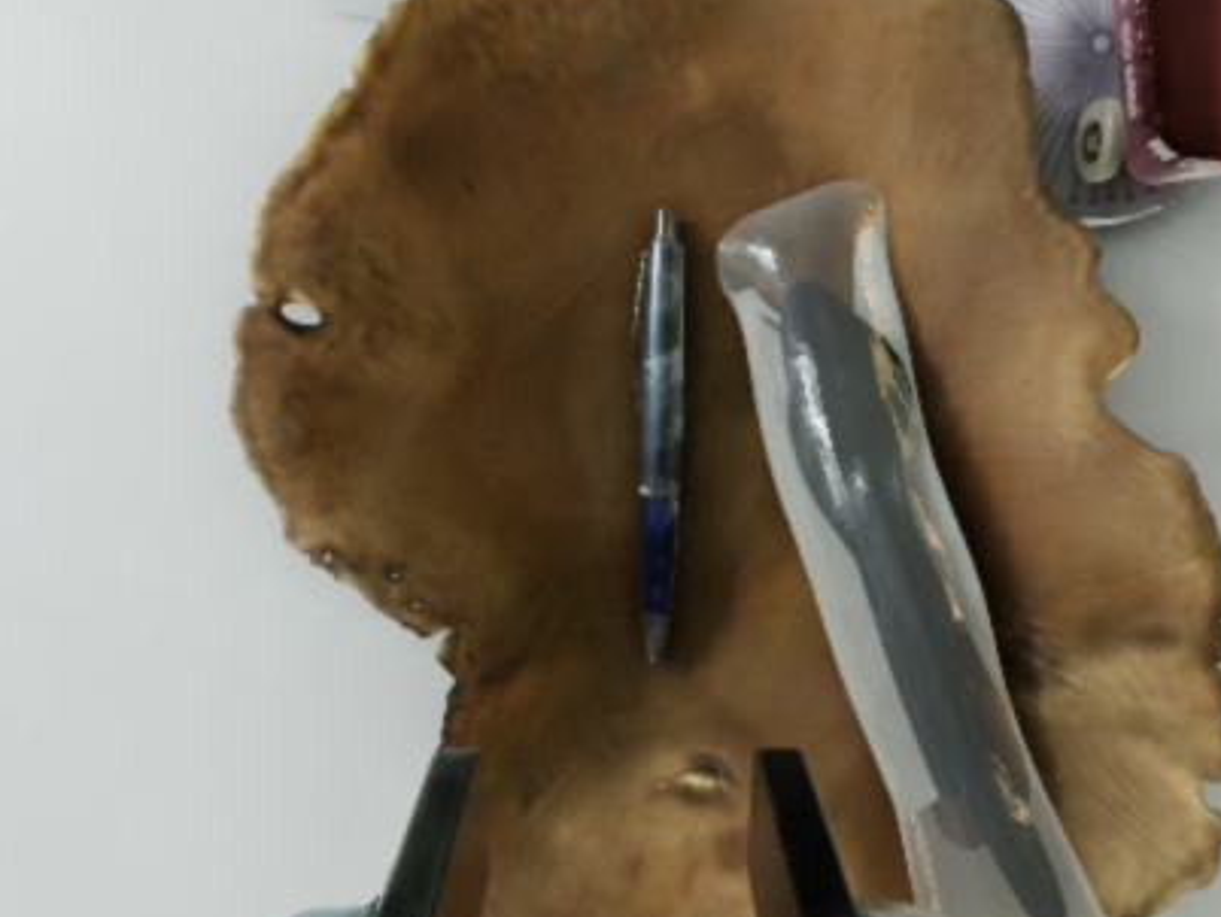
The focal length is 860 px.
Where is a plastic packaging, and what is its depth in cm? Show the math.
Pixel: (821, 447)
Edge pixels: (823, 624), (977, 575)
Size in pixels = sqrt((977 - 823)^2 + (624 - 575)^2) = 162 px
Real size: about 4.3 cm
Distance from the camera = focal length * real size / size in pixels = 860 * 4.3 / 162 = 22.8 cm
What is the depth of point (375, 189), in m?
0.237
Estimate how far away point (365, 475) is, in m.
0.246
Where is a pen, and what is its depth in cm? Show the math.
Pixel: (660, 390)
Edge pixels: (657, 213), (657, 664)
Size in pixels = 664 - 213 = 451 px
Real size: about 13.6 cm
Distance from the camera = focal length * real size / size in pixels = 860 * 13.6 / 451 = 25.9 cm
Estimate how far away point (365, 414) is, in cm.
24.7
